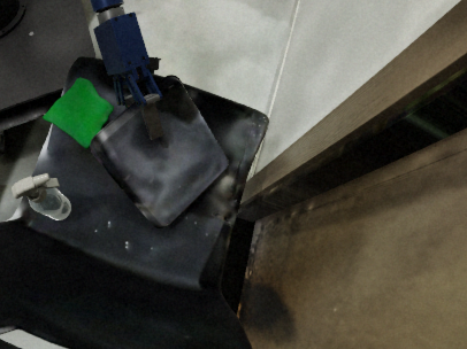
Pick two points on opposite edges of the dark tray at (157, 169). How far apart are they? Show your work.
Physical size: about 18.5 cm
Edge pixels: (121, 188), (203, 119)
Size in the image = sqrt((203 - 121)^2 + (188 - 119)^2) = 107 px
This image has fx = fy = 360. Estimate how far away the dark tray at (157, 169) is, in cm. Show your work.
Depth = focal length * physical size / size in the image = 360 * 18.5 / 107 = 62.2 cm
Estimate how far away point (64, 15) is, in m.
0.799
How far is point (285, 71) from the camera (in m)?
1.162
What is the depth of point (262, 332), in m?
0.832
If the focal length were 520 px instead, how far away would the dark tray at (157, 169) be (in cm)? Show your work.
Depth = focal length * physical size / size in the image = 520 * 18.5 / 107 = 89.9 cm
